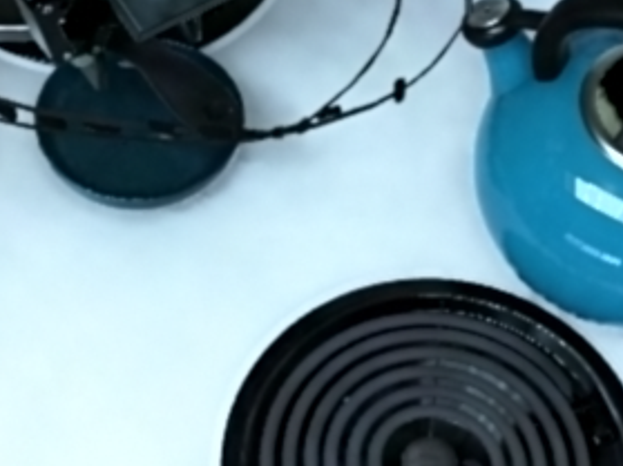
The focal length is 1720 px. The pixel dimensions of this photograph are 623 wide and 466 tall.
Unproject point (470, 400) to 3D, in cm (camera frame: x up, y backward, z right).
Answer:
(-9.7, -99.0, 9.1)

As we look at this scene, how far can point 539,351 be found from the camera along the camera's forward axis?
100.9 cm

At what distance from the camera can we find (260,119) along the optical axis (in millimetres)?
1098

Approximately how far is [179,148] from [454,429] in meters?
0.244

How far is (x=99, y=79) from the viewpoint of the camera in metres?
1.027

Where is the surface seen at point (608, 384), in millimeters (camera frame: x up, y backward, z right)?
(-89, -1004, 174)

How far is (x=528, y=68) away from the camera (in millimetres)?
992

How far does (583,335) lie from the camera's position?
1.024 metres

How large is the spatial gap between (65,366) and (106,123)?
0.216 m

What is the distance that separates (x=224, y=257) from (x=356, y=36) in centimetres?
19.0

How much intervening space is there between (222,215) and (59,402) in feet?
0.506

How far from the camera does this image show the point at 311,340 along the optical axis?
101.4 centimetres

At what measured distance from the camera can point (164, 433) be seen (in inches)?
38.65

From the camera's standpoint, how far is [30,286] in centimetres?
102.8

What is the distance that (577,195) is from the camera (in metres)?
0.949

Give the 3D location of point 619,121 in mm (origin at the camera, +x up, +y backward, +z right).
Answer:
(64, -971, 175)
